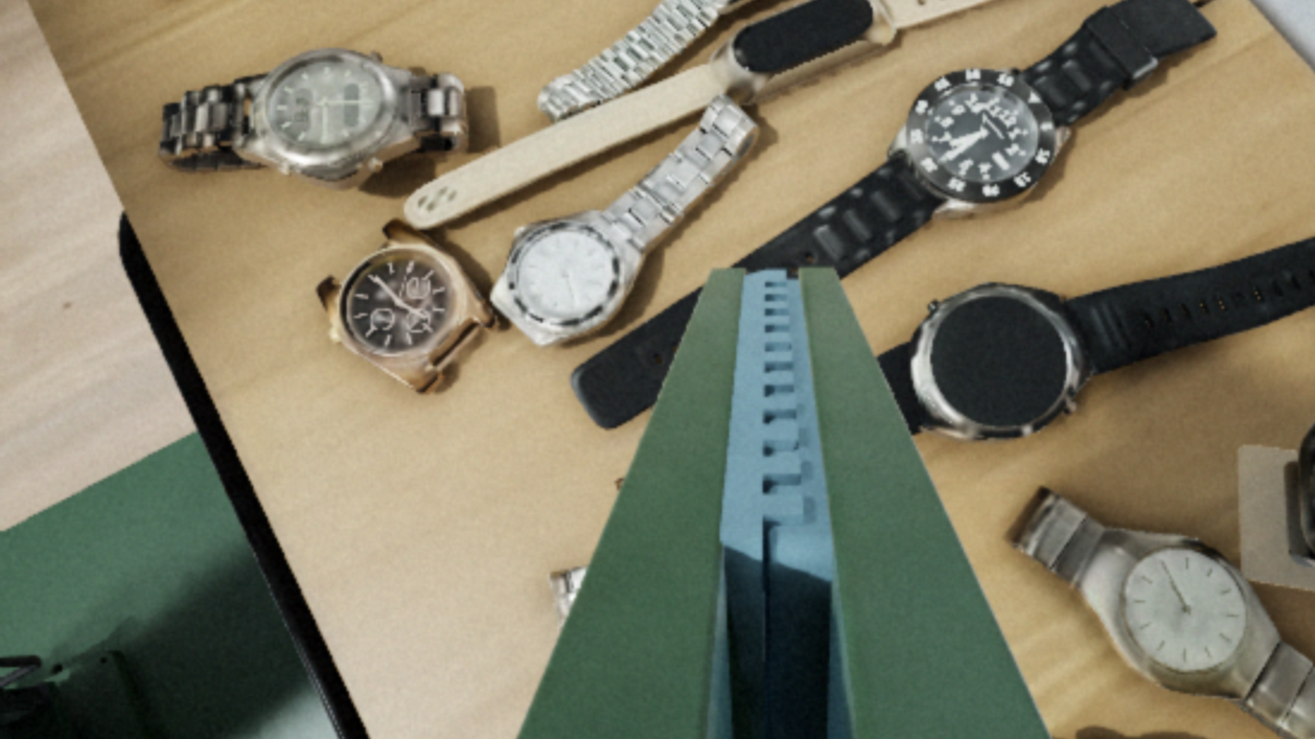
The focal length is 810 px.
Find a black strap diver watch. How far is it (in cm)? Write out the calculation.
Pixel: (945, 168)
Endpoints: (934, 79), (1030, 192)
Size in pixels = √((1030 − 934)² + (192 − 79)²) = 148 px
Actual size ≈ 4.6 cm
Distance from the camera = focal length × actual size / size in pixels = 810 × 4.6 / 148 = 25.2 cm
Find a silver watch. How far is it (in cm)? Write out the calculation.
Pixel: (577, 290)
Endpoints: (514, 324), (733, 105)
Size in pixels = √((733 − 514)² + (324 − 105)²) = 310 px
Actual size ≈ 9.4 cm
Distance from the camera = focal length × actual size / size in pixels = 810 × 9.4 / 310 = 24.6 cm
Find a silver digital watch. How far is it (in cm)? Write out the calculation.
Pixel: (316, 135)
Endpoints: (165, 104), (468, 130)
Size in pixels = √((468 − 165)² + (130 − 104)²) = 304 px
Actual size ≈ 9.4 cm
Distance from the camera = focal length × actual size / size in pixels = 810 × 9.4 / 304 = 25.0 cm
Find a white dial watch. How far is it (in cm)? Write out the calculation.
Pixel: (1151, 579)
Endpoints: (1162, 687), (1252, 589)
Size in pixels = √((1252 − 1162)² + (687 − 589)²) = 133 px
Actual size ≈ 3.6 cm
Distance from the camera = focal length × actual size / size in pixels = 810 × 3.6 / 133 = 21.9 cm
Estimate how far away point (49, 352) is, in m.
1.14
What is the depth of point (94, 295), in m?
1.16
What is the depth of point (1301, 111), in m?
0.26
